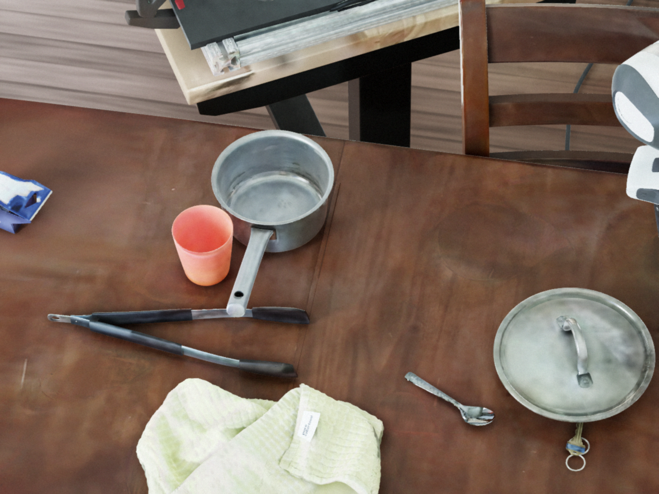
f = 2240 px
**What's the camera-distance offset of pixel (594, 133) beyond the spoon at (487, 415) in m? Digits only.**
1.28

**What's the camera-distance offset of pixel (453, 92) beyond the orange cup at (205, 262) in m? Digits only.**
1.25

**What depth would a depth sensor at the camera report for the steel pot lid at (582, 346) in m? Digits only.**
2.65

